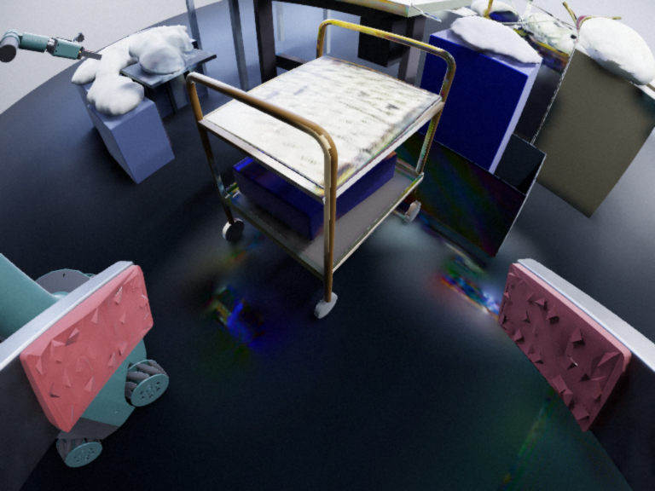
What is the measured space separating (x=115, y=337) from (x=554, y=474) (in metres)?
1.18

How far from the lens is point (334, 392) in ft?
2.79

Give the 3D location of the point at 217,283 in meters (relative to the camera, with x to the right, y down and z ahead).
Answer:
(-0.371, 0.127, 1.045)

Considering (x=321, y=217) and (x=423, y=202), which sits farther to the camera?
(x=423, y=202)

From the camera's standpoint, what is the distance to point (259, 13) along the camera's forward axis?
4.443ft

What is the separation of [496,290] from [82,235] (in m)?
1.70

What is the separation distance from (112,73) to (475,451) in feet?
6.98

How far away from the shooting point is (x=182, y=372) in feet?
2.84

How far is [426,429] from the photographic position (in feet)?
2.57

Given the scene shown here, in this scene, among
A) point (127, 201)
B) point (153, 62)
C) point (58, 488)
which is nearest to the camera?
point (58, 488)

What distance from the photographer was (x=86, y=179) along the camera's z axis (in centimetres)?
136.3

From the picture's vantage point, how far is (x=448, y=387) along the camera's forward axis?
0.85m

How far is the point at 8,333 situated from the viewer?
44.2 centimetres

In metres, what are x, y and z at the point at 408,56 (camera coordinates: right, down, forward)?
(0.306, -0.710, 1.054)

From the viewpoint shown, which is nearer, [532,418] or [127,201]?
[532,418]

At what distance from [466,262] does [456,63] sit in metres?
0.68

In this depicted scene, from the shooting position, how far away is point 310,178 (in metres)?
0.60
